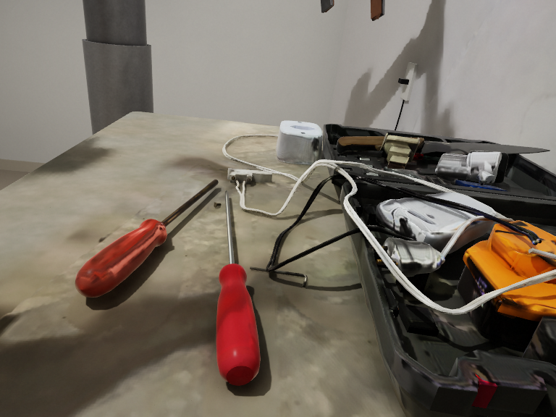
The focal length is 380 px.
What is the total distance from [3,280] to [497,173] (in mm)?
571

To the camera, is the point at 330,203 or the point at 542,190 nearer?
the point at 330,203

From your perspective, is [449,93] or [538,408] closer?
[538,408]

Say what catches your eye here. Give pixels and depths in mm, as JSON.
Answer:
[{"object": "black cord", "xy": [528, 234], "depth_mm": 274}, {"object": "white cable", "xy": [376, 243], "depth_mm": 280}, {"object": "white cylinder", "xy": [476, 166], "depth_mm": 497}, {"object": "white socket box", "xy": [296, 137], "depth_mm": 555}, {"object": "beige plug adapter", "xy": [394, 156], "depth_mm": 547}, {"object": "red screwdriver", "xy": [234, 322], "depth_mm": 226}]

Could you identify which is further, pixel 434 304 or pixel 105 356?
pixel 434 304

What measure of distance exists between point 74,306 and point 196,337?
8.8 cm

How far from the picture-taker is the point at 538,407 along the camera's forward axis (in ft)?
0.664

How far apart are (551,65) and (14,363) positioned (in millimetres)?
857

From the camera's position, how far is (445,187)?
0.426 m

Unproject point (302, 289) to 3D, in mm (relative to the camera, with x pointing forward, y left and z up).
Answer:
(301, -19, -65)

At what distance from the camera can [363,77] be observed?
5.705ft

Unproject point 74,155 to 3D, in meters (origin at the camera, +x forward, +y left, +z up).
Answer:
(0.514, 0.276, 0.072)

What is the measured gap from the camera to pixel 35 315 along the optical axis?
0.813 feet

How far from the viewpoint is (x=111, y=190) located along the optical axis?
16.87 inches

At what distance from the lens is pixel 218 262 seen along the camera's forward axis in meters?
0.323

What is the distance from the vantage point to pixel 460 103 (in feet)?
3.131

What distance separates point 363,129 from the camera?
64.4 centimetres

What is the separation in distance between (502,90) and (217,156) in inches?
25.13
